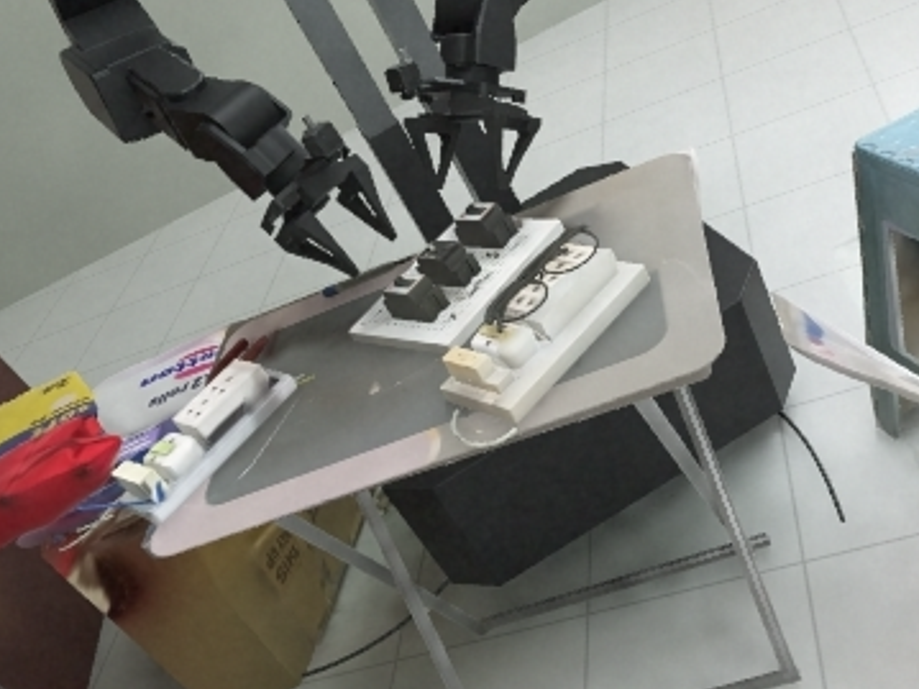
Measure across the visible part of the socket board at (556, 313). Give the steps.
True size ≈ 19.7 cm
Opposite edges: (463, 407), (614, 256)
Apparent size = √((614 − 463)² + (407 − 256)²) = 214 px
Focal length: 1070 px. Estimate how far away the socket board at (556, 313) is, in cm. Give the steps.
Distance = focal length × true size / apparent size = 1070 × 19.7 / 214 = 98.5 cm
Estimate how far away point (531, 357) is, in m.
0.954
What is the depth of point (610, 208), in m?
1.134
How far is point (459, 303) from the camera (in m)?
1.090
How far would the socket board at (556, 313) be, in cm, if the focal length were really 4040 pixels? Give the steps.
Distance = focal length × true size / apparent size = 4040 × 19.7 / 214 = 371.9 cm
